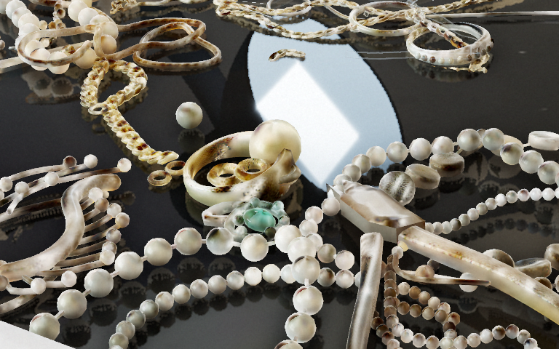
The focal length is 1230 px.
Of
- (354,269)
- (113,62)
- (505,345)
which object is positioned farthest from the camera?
(113,62)

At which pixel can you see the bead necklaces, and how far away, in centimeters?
[68,306], 25.7 centimeters

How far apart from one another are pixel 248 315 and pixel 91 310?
0.034 metres

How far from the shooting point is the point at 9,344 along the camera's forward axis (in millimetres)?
239

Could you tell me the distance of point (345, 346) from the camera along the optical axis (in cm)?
25.1

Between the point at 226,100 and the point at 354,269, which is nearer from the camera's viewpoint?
the point at 354,269

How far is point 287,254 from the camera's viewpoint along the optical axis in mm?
280

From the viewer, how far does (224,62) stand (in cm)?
36.5

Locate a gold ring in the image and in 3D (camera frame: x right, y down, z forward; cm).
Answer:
(269, 139), at (-0.2, -0.8, 30.1)

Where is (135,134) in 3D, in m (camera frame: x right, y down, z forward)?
(-0.038, -0.011, 0.325)

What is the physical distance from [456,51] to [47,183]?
0.412 ft

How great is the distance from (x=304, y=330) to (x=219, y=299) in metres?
0.027

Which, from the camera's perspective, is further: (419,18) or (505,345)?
(419,18)

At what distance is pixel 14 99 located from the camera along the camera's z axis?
1.149ft

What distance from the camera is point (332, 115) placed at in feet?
1.099

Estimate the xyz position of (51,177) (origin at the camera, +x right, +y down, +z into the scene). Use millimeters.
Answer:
(-56, 1, 301)

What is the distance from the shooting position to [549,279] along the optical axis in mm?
268

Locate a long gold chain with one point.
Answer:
(259, 11)

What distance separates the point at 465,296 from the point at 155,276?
68mm

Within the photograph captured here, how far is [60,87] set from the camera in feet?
1.167
